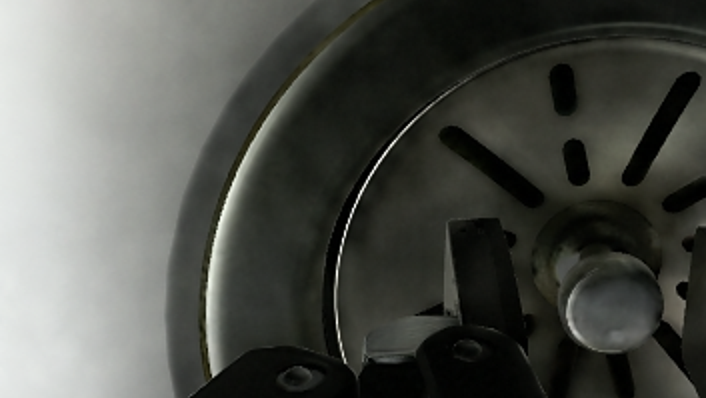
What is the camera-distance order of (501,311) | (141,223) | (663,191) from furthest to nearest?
(663,191) → (141,223) → (501,311)

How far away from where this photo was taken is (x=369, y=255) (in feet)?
0.580

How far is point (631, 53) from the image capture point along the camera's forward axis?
0.532ft

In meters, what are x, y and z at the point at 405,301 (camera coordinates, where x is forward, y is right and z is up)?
(0.183, 0.008, -0.016)

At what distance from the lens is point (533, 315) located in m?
0.193

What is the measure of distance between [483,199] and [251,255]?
0.039 meters

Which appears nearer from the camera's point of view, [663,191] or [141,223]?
[141,223]

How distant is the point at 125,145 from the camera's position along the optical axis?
15.8 centimetres

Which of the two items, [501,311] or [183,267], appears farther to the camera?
[183,267]

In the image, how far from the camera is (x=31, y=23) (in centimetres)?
15.1

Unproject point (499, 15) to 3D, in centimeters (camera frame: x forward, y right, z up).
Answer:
(15.4, 1.9, 2.4)

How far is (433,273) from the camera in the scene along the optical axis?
7.26 inches

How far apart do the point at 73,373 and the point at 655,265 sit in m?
0.092

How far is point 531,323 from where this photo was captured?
0.193 metres

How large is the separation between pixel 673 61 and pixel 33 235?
9.1cm

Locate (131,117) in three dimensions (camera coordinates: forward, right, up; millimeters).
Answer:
(156, -29, 11)

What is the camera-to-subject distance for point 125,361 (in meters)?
0.170

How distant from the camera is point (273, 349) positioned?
12.6 cm

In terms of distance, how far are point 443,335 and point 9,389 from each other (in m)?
0.074

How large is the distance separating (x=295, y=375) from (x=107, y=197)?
0.051 metres

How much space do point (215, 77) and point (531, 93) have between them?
4.5cm

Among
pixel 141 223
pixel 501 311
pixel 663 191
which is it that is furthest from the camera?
pixel 663 191
